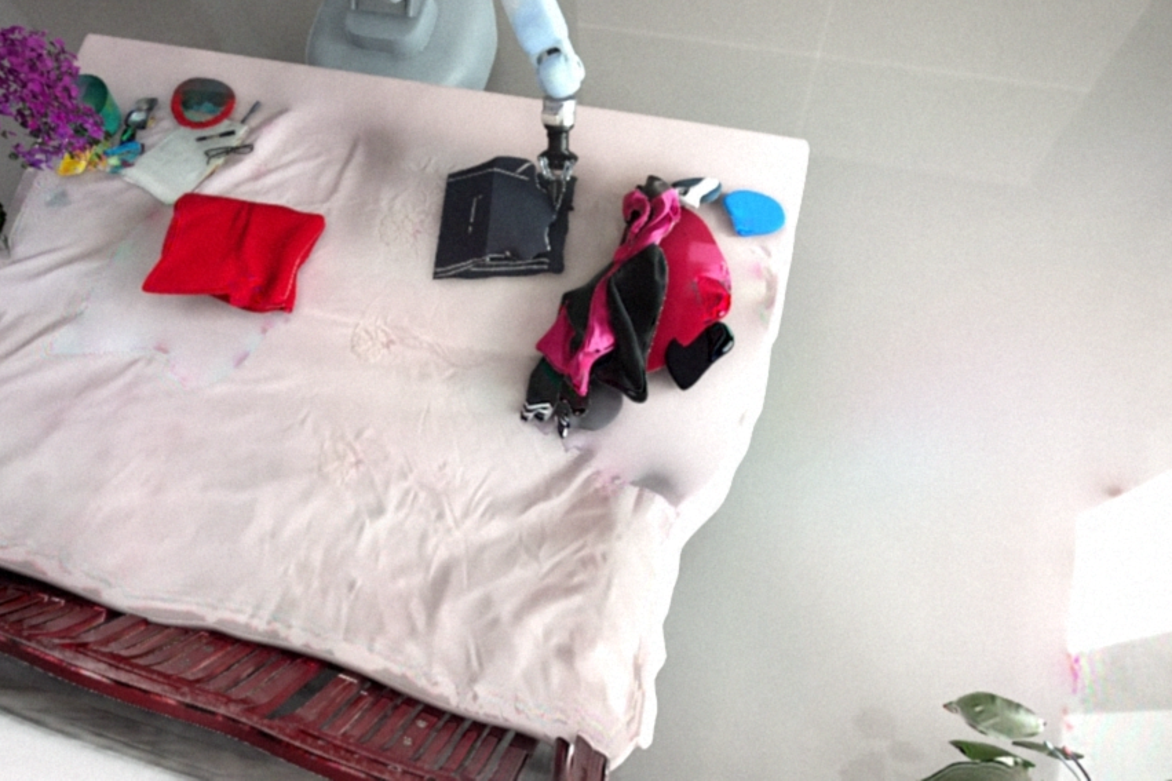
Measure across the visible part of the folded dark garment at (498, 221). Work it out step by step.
Real span ≈ 31.7 cm
Edges: (442, 213), (568, 231)
Span in pixels = √((568 − 442)² + (231 − 213)²) = 127 px
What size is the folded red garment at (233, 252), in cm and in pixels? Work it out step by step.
Real span ≈ 35.0 cm
Edges: (164, 239), (302, 265)
Span in pixels = √((302 − 164)² + (265 − 239)²) = 140 px
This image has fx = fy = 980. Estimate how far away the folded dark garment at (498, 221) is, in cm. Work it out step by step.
Depth = focal length × real span ÷ span in pixels = 980 × 31.7 ÷ 127 = 244.6 cm
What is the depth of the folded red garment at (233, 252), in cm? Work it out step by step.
Depth = focal length × real span ÷ span in pixels = 980 × 35.0 ÷ 140 = 245.0 cm
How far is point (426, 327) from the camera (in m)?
2.34
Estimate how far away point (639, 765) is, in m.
2.36
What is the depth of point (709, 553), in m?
2.52
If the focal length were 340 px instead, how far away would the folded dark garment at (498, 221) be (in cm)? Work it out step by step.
Depth = focal length × real span ÷ span in pixels = 340 × 31.7 ÷ 127 = 84.9 cm
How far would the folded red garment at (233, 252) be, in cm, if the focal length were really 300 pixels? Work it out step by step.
Depth = focal length × real span ÷ span in pixels = 300 × 35.0 ÷ 140 = 75.0 cm
